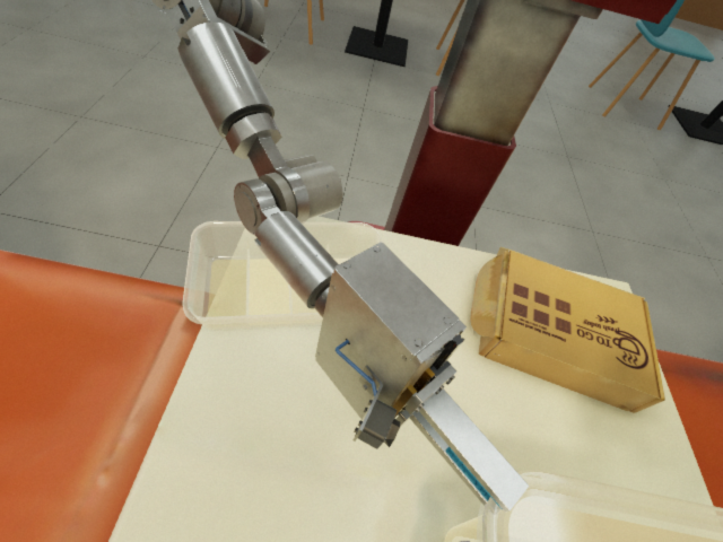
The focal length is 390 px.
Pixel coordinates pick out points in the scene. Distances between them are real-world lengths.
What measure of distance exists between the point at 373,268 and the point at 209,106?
0.816 feet

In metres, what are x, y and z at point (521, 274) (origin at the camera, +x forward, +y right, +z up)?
(0.521, 0.212, -0.005)

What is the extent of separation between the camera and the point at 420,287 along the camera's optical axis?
259 mm

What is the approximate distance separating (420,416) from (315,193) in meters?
0.224

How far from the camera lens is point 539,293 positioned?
50.8 centimetres

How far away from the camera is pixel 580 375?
460mm

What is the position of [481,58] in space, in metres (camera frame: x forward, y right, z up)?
(0.506, 0.155, 0.274)

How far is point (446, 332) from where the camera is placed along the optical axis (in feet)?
0.792

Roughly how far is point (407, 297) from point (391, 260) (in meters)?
0.031

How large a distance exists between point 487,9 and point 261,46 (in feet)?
0.897

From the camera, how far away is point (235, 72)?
370mm

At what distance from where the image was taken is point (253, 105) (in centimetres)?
37.2

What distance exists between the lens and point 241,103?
367mm

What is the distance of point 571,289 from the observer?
1.711 ft

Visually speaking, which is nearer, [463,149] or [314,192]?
[314,192]

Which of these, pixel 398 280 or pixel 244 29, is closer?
pixel 398 280

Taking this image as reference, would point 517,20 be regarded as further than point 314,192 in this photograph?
Yes

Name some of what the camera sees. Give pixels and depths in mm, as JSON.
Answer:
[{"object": "brown cardboard box", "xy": [549, 305], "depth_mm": 498}]
